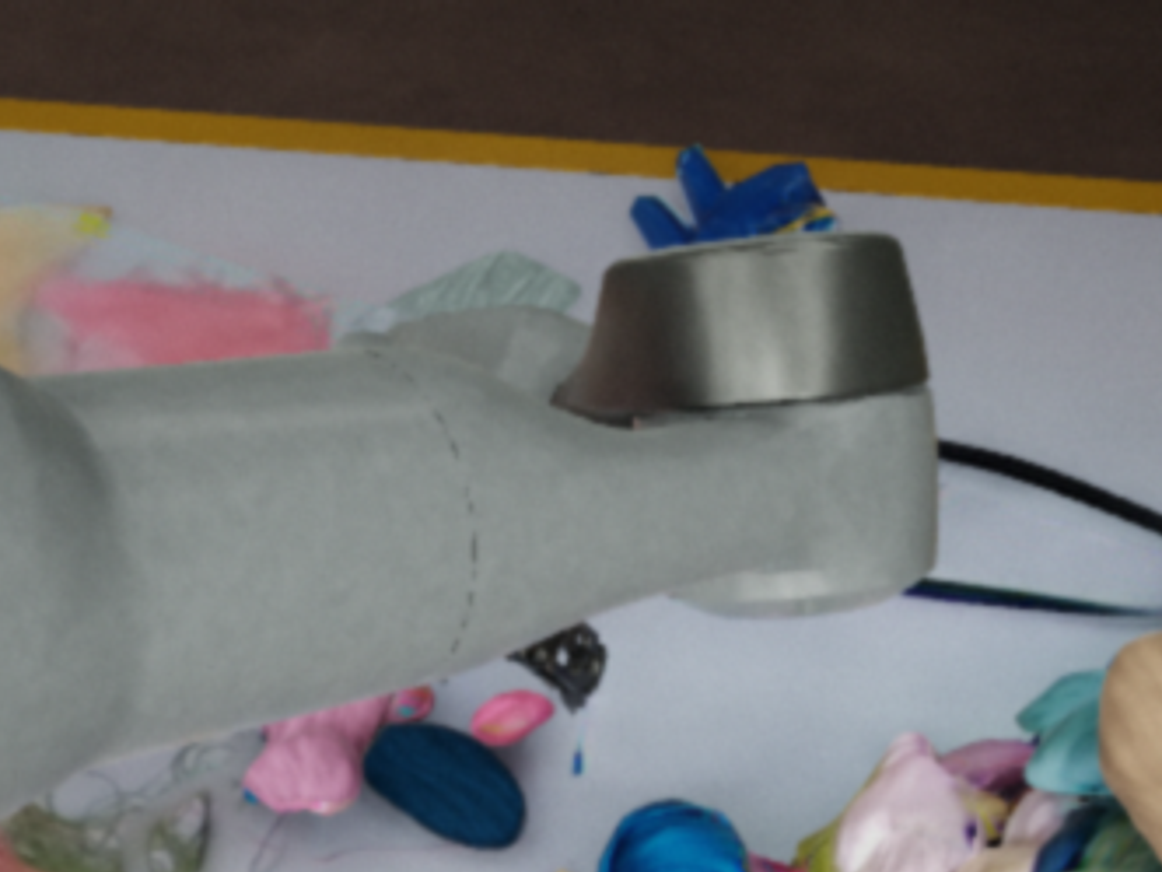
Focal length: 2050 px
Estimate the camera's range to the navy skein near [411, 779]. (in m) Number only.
1.23
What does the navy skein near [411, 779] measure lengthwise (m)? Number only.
0.11
